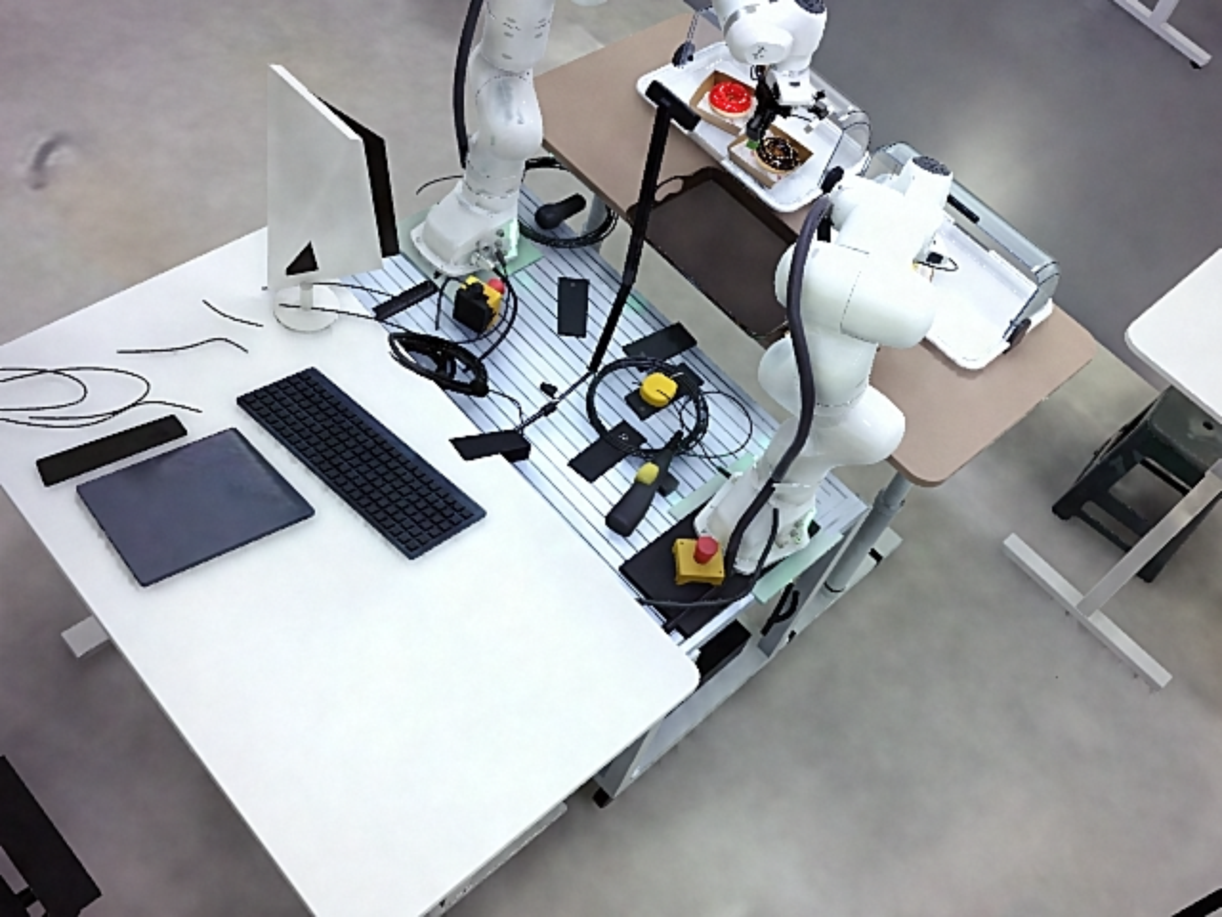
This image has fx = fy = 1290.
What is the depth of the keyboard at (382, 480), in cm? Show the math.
Physical span: about 42.7 cm
Opposite edges: (267, 384), (450, 537)
Apparent span = sqrt((450 - 267)^2 + (537 - 384)^2) = 239 px
Distance = focal length * physical span / apparent span = 1290 * 42.7 / 239 = 230.5 cm
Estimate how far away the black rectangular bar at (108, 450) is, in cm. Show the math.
Physical span: about 23.4 cm
Opposite edges: (40, 474), (182, 424)
Apparent span = sqrt((182 - 40)^2 + (474 - 424)^2) = 151 px
Distance = focal length * physical span / apparent span = 1290 * 23.4 / 151 = 199.9 cm
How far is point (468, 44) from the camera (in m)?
2.181
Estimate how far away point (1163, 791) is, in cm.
306.2
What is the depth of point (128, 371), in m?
2.207
